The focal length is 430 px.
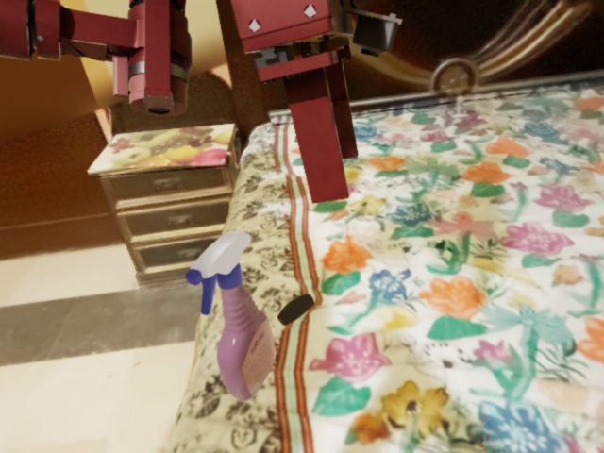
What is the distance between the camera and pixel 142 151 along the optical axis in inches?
52.54

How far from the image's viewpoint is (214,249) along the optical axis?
49.2cm

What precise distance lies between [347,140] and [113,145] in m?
1.254

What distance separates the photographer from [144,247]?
1.450 meters

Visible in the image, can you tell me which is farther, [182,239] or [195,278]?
[182,239]

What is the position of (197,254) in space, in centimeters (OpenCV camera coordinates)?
(-35.7, 9.5, 148.7)

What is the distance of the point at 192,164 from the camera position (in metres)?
1.270

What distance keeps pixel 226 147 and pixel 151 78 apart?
2.793 ft

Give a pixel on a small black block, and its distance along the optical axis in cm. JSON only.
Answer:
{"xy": [294, 310], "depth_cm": 71.7}

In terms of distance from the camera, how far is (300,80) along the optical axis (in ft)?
0.753

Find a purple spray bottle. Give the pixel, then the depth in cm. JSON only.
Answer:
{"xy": [248, 360], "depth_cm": 57.1}

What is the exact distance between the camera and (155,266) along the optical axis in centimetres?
149.8

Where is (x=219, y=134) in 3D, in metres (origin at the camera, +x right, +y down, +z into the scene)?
(-0.263, -0.293, 1.386)

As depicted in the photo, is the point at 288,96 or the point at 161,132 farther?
the point at 161,132

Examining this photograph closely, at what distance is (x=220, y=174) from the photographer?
1.327 metres

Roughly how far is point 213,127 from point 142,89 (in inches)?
37.81

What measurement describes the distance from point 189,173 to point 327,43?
1106 millimetres

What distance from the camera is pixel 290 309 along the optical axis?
28.22 inches

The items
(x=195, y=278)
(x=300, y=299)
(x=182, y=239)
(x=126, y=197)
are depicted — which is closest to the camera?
(x=195, y=278)
